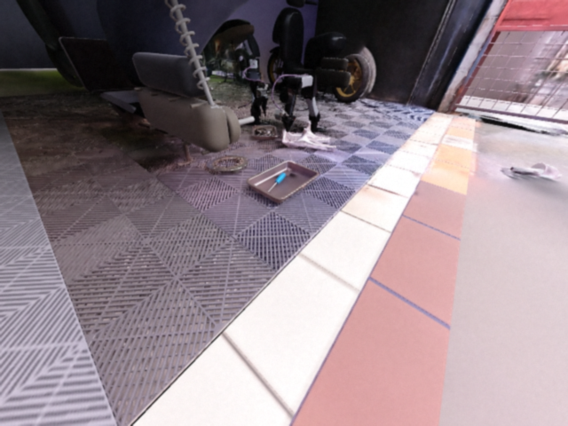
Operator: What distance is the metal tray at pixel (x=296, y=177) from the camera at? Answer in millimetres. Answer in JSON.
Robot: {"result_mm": 967}
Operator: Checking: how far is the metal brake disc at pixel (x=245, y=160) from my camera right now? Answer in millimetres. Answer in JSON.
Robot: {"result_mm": 1059}
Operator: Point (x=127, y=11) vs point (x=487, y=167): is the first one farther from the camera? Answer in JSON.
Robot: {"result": false}
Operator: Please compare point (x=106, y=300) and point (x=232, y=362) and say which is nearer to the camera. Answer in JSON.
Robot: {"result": "point (x=232, y=362)"}
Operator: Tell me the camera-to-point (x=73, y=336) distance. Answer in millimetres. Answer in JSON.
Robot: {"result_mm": 412}
